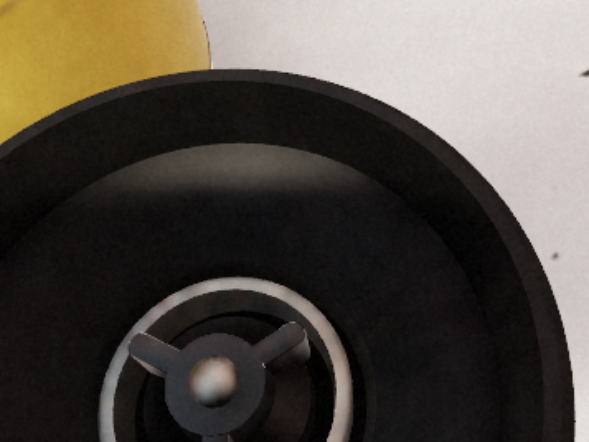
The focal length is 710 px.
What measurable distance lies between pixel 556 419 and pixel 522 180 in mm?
161

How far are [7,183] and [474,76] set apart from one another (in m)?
0.18

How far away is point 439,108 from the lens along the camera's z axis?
0.22 metres

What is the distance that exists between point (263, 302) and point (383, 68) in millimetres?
163

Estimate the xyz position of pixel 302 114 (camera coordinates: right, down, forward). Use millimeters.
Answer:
(1, -11, 74)

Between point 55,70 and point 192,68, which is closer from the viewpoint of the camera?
point 55,70

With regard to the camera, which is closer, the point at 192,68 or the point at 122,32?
the point at 122,32

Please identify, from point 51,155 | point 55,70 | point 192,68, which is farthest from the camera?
point 192,68

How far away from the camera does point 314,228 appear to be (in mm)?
79

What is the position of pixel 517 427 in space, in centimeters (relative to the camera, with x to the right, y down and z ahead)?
(1.9, 1.8, 6.0)

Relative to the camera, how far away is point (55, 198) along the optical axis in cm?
7.7

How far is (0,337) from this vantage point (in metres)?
0.07

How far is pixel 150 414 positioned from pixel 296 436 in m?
0.01

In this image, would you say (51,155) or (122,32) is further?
(122,32)

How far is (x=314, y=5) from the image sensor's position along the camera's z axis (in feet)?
0.79

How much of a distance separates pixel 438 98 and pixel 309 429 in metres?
0.17

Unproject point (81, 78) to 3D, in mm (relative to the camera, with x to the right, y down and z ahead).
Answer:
(-37, -25, 128)

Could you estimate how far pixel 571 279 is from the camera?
0.19 meters

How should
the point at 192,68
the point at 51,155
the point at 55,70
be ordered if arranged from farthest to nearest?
the point at 192,68, the point at 55,70, the point at 51,155

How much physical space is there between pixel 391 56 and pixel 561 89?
0.185ft

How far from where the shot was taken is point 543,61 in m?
0.22

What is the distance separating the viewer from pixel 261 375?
6.7 cm

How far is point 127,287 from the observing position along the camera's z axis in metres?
0.08
